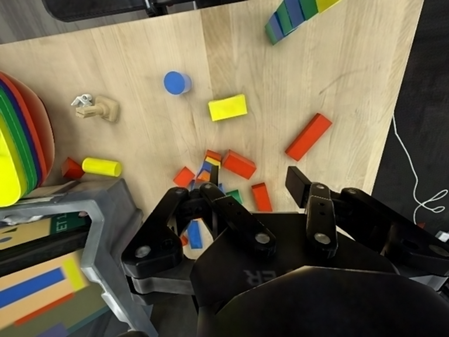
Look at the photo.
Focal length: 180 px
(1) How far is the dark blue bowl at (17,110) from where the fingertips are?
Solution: 31.7cm
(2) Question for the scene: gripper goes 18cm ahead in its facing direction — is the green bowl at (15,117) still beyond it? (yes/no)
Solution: no
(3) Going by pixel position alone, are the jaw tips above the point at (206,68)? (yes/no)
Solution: no
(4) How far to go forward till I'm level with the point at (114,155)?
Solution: 18.7cm
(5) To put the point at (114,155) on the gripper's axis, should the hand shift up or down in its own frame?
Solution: down
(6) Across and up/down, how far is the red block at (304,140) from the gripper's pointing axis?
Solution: right 12.6cm; down 1.4cm
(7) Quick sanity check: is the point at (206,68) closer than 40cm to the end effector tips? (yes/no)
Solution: yes
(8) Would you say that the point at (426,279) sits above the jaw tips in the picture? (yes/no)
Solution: no
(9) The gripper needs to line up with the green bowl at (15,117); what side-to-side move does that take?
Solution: left 29.9cm
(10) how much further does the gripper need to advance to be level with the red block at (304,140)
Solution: 16.5cm
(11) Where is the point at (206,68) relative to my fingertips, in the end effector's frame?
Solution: left 5.3cm; up 10.5cm; forward 17.8cm
